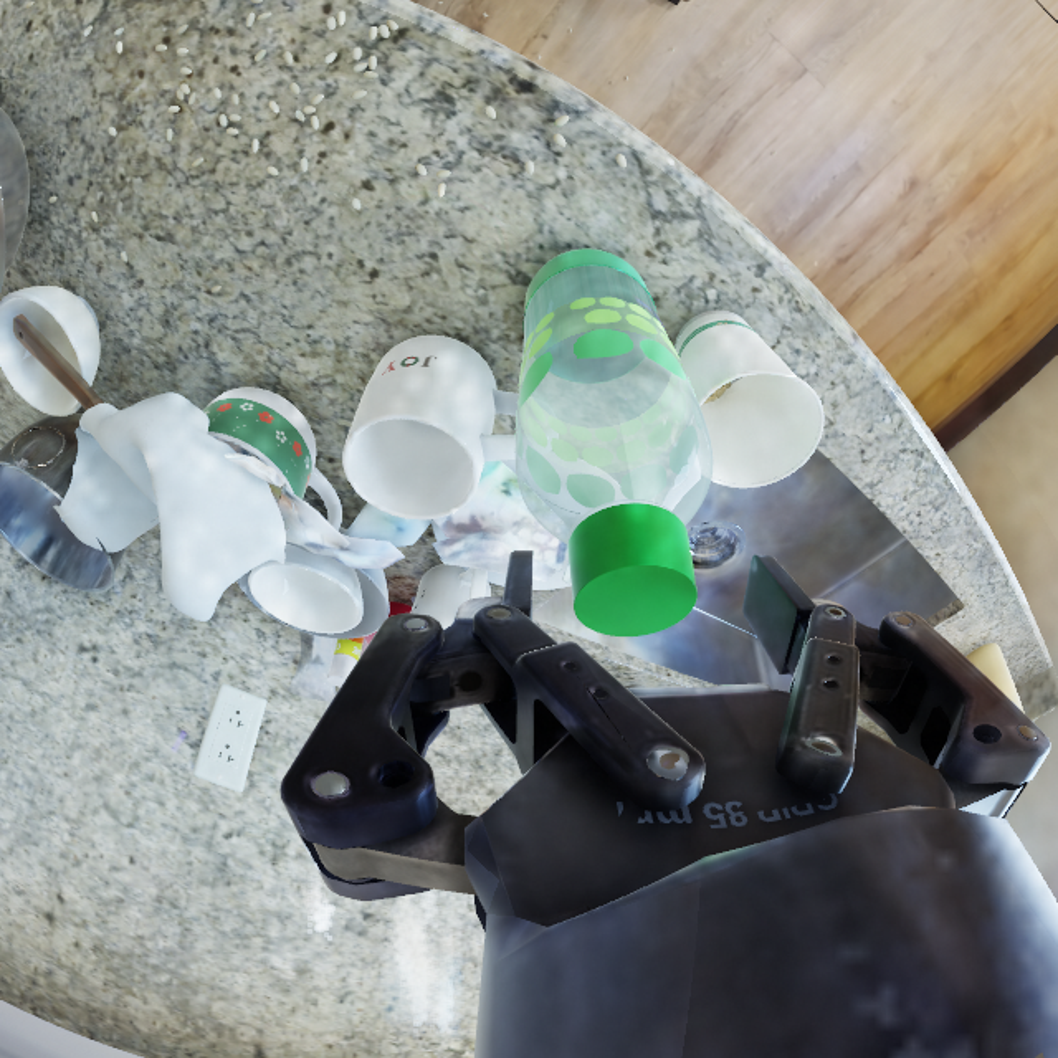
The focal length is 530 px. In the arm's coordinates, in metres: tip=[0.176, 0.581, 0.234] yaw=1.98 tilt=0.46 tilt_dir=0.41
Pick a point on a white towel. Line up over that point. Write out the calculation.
White towel: at (209, 509)
Where the gripper would land: (597, 291)
Gap right in the picture ~ -0.256 m
Gap up in the picture ~ -0.085 m
Picture right, in the arm's axes = (cos(yaw), sin(yaw)) = (cos(1.98), sin(1.98)) = (-0.398, 0.917)
Picture up, in the arm's axes = (-sin(yaw), cos(yaw)) = (-0.917, -0.398)
Move = gap right * picture right + gap up * picture up = -0.256 * (-0.398, 0.917) + (-0.085) * (-0.917, -0.398) = (0.180, -0.201) m
Target = tip + move = (0.176, 0.581) + (0.180, -0.201) = (0.356, 0.380) m
Length of the move = sqrt(0.180**2 + (-0.201)**2) = 0.270 m
Lined up before moving (within 0.02 m)? 0.270 >= 0.02, so no
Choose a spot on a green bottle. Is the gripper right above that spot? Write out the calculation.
Green bottle: at (602, 450)
Where the gripper would land: (597, 291)
Gap right in the picture ~ -0.012 m
Gap up in the picture ~ 0.019 m, ignoring height (the point only appears below the landing spot because of the viewpoint)
Picture right, in the arm's axes = (cos(yaw), sin(yaw)) = (cos(1.98), sin(1.98)) = (-0.398, 0.917)
Picture up, in the arm's axes = (-sin(yaw), cos(yaw)) = (-0.917, -0.398)
Move = gap right * picture right + gap up * picture up = -0.012 * (-0.398, 0.917) + 0.019 * (-0.917, -0.398) = (-0.013, -0.019) m
Target = tip + move = (0.176, 0.581) + (-0.013, -0.019) = (0.163, 0.562) m
Length of the move = sqrt((-0.013)**2 + (-0.019)**2) = 0.023 m
Lined up (within 0.02 m)? 0.023 >= 0.02, so no
